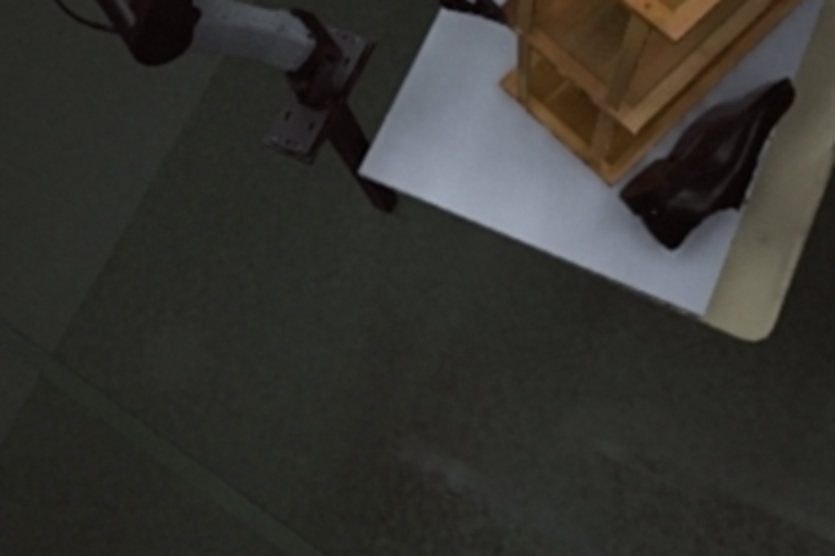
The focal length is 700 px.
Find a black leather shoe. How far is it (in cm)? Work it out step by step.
Position in the image: (672, 200)
Edges: (648, 231), (796, 90)
Span in pixels = sqrt((796 - 648)**2 + (231 - 90)**2) = 204 px
Real span ~ 27.0 cm
Depth = focal length * real span / span in pixels = 700 * 27.0 / 204 = 92.6 cm
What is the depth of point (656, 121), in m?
0.978
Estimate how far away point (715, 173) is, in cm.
87.1
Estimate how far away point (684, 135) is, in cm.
95.4
